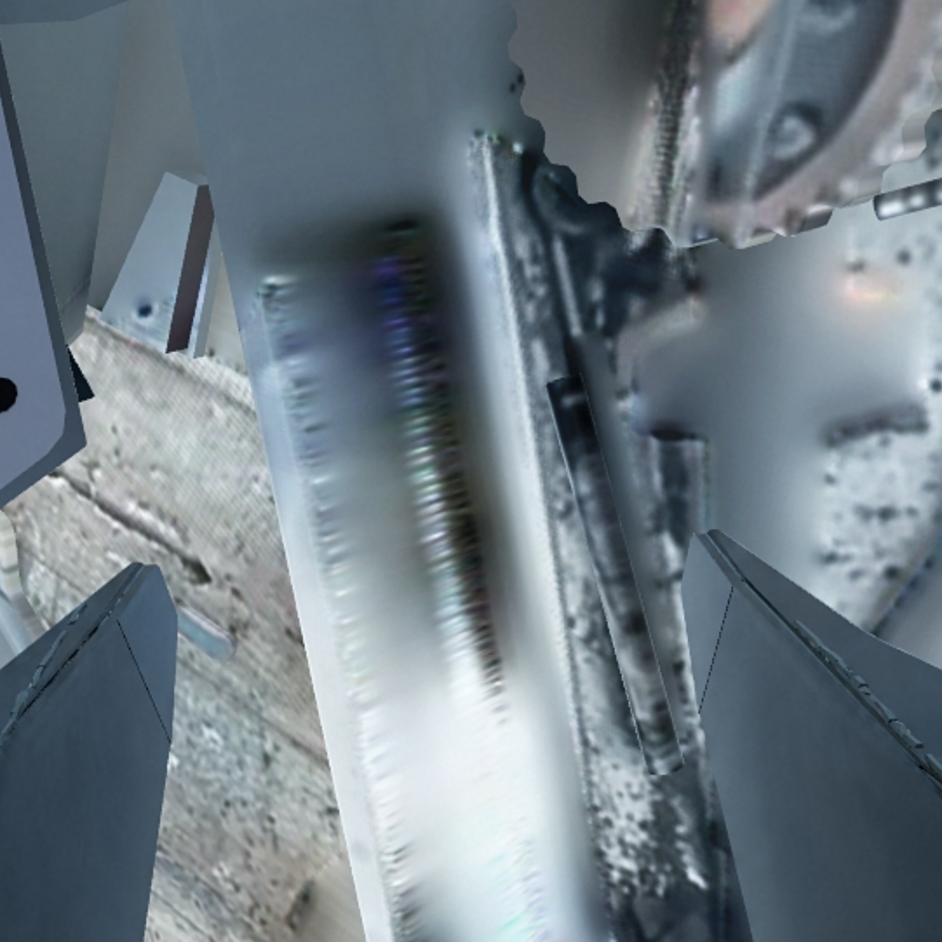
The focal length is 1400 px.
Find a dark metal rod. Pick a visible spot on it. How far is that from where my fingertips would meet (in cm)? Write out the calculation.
Where the fingertips would meet: pixel (420, 534), depth: about 14.2 cm
Dark metal rod: pixel (605, 540), depth: about 28.8 cm
Ahead = object depth - fingertip depth = 28.8 - 14.2 = 14.6 cm
Right of the fingertips: about 3.7 cm
Down from the fingertips: about 1.1 cm
Straight-line distance = sqrt(ahead^2 + right^2 + down^2) = sqrt(14.6^2 + 3.7^2 + 1.1^2) = 15.1 cm
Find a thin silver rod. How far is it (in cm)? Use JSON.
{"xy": [888, 204], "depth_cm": 24.3}
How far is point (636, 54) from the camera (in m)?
0.26
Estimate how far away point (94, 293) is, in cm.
36.8
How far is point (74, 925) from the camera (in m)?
0.11
